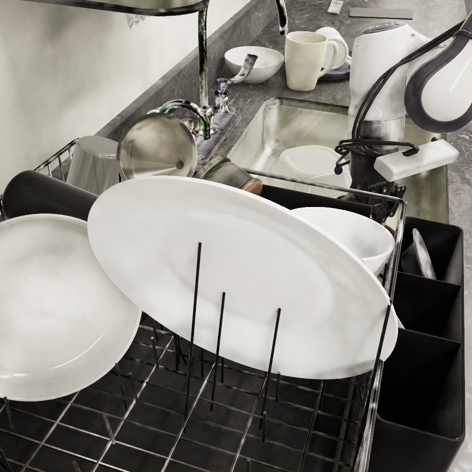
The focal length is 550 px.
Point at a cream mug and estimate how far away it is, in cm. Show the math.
Location: (300, 54)
Opposite edges: (311, 31), (311, 90)
Apparent span = 90 − 31 = 59 px
Physical span ≈ 13.1 cm
Distance = focal length × physical span / apparent span = 550 × 13.1 / 59 = 122.1 cm
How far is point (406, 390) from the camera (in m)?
0.473
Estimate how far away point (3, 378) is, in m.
0.471
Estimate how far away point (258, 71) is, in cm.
123.8
